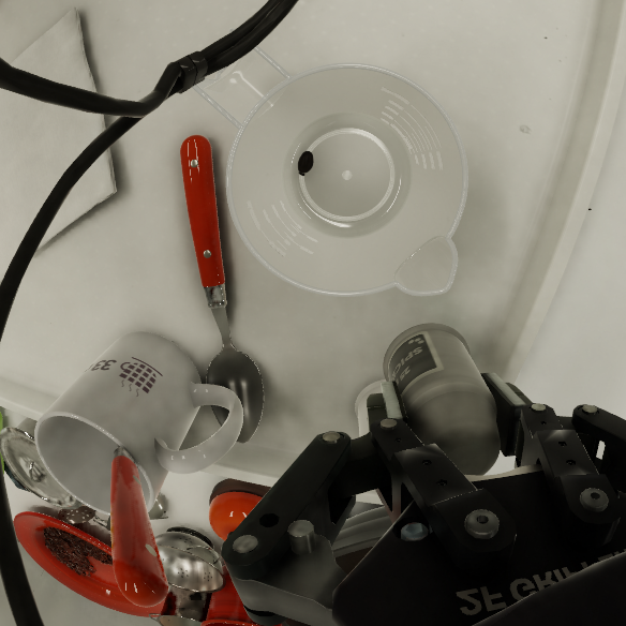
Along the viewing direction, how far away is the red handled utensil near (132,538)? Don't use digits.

Nine centimetres

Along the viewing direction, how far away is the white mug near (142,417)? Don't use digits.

Eighteen centimetres

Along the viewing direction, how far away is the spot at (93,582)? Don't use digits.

Forty-three centimetres

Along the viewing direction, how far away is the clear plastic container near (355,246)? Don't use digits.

Nineteen centimetres

